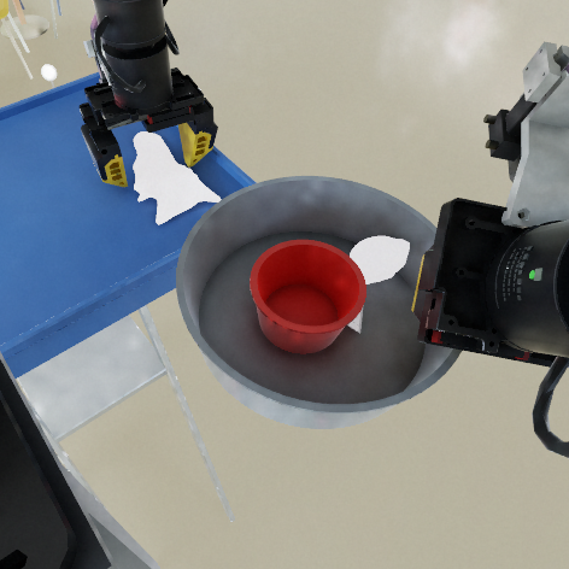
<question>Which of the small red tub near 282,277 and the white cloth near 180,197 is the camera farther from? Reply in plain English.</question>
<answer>For the small red tub near 282,277 versus the white cloth near 180,197, the deeper object is the white cloth.</answer>
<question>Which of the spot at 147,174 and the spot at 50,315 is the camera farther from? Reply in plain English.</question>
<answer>For the spot at 147,174 versus the spot at 50,315, the deeper object is the spot at 147,174.</answer>
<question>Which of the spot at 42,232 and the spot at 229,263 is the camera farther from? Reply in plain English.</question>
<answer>For the spot at 42,232 versus the spot at 229,263, the deeper object is the spot at 42,232.</answer>
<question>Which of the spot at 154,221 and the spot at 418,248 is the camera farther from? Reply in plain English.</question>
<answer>For the spot at 154,221 versus the spot at 418,248, the deeper object is the spot at 154,221.</answer>
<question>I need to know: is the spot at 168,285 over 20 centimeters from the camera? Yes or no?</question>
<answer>Yes.</answer>
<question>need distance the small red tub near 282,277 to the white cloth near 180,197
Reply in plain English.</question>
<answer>Measured point to point, the small red tub near 282,277 and the white cloth near 180,197 are 23.4 centimeters apart.</answer>
